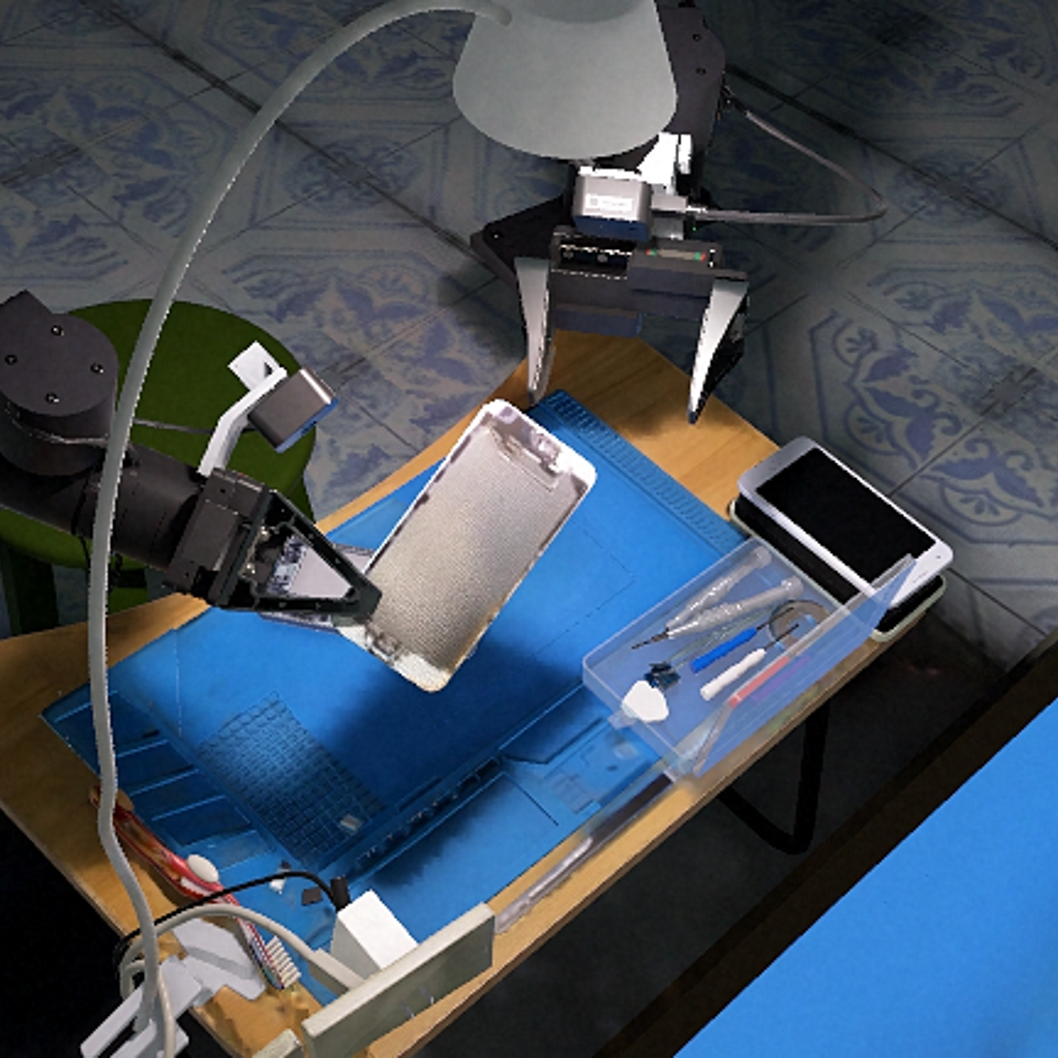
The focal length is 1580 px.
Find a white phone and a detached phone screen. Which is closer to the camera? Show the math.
White phone: at (873, 532), depth ≈ 111.3 cm
Detached phone screen: at (432, 618), depth ≈ 84.6 cm
Comparison: 84.6 < 111.3
Closer: detached phone screen
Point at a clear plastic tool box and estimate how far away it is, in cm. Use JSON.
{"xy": [718, 728], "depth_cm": 94.6}
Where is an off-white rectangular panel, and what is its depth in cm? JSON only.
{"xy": [439, 953], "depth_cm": 80.6}
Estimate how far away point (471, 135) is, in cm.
220.2
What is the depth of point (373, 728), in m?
1.021
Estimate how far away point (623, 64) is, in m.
0.602
